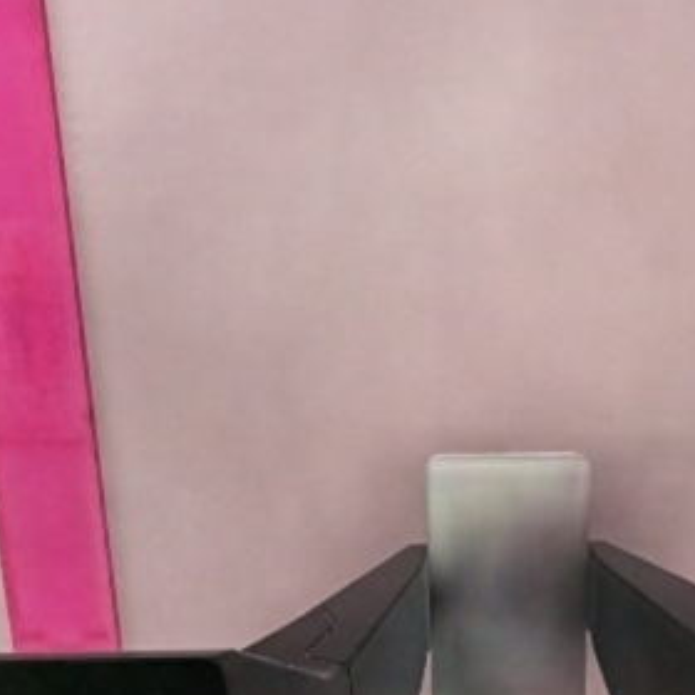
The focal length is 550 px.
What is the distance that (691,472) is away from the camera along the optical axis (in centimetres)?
11.8

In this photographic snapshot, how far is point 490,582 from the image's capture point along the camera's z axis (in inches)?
3.52

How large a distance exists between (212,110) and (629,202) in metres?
0.098

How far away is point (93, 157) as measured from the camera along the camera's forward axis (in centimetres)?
16.2

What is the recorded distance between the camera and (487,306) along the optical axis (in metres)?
0.136

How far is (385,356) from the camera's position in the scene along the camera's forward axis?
0.140 metres

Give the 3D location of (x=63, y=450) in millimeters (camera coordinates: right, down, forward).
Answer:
(-67, 30, 153)

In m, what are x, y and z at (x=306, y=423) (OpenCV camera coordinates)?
(-0.008, 0.022, 0.142)

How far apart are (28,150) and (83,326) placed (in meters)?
0.039

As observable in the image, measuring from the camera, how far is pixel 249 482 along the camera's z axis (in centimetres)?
14.3

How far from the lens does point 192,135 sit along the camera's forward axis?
0.157m

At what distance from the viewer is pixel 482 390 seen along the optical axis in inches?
5.23

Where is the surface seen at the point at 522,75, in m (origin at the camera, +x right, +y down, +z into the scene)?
(0.043, -0.056, 0.141)

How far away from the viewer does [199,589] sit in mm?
143
